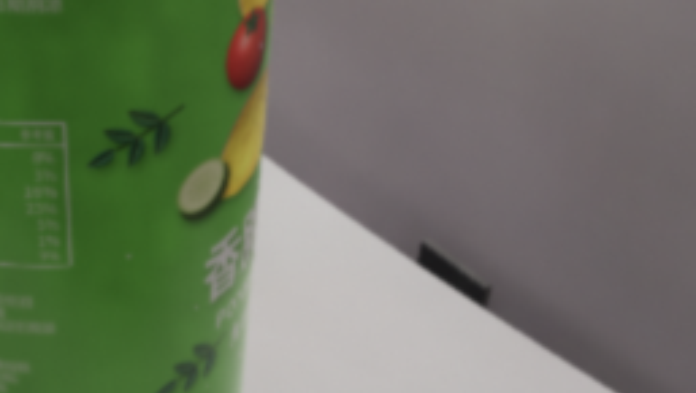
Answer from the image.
Measure the straight-line distance from the spot at (423, 44) to the spot at (567, 128). Answer in cm.
Answer: 16.8 cm.
I need to know which of the spot at (396, 128) and the spot at (621, 44) is farther from the camera.
Answer: The spot at (396, 128).
How much more distant than the spot at (345, 364) is the spot at (423, 44) (cm)?
Answer: 51.1 cm.
How far is the spot at (621, 44) from the spot at (337, 90) (cm)?
Answer: 34.6 cm.
What's the distance to the spot at (567, 128) from the camera position (cm)?
Answer: 73.1 cm.
The spot at (174, 210) vs the spot at (337, 90), which is nearer the lens?
Answer: The spot at (174, 210).
